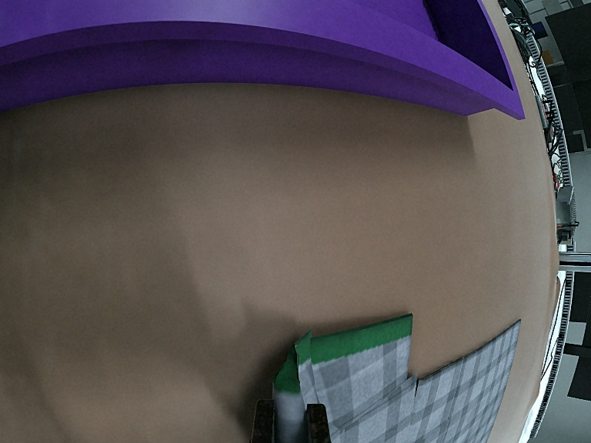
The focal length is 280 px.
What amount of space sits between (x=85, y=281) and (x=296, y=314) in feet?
0.317

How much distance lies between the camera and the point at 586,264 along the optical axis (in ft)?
1.315

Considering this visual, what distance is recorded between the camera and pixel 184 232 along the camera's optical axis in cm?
10.8

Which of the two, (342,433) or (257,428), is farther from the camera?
(342,433)

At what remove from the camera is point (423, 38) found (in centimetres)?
9.8

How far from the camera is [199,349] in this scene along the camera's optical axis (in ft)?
0.354

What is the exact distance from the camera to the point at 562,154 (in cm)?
69.0

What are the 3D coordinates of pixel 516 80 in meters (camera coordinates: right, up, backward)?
(0.447, 0.285, -0.391)

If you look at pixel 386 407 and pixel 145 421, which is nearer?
pixel 145 421

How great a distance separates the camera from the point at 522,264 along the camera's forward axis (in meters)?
0.319

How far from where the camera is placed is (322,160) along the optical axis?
142 mm

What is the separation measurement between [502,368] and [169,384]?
420 millimetres

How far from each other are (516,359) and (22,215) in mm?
608

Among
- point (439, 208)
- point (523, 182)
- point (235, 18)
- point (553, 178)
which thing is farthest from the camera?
point (553, 178)

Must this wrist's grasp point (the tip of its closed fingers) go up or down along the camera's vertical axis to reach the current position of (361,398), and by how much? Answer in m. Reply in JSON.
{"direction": "down", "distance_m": 0.029}

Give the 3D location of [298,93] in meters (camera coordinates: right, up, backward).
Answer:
(0.001, 0.067, -0.136)

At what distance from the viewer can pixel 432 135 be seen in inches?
7.65

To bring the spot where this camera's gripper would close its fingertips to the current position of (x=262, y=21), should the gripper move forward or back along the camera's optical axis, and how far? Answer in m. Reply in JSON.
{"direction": "back", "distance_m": 0.030}

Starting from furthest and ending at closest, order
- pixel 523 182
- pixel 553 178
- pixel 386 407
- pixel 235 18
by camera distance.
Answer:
pixel 553 178, pixel 523 182, pixel 386 407, pixel 235 18

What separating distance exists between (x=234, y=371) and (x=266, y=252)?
5.8 centimetres

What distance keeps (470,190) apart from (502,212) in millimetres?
98

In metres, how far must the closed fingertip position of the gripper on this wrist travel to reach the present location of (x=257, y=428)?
0.022

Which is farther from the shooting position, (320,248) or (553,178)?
(553,178)

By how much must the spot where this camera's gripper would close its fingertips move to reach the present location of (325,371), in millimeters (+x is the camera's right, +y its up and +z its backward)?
(18, 0, -36)

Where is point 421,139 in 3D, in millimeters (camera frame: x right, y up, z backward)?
(93, 60, -186)

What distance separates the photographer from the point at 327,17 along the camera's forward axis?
71 millimetres

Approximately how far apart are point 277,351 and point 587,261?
2.455 ft
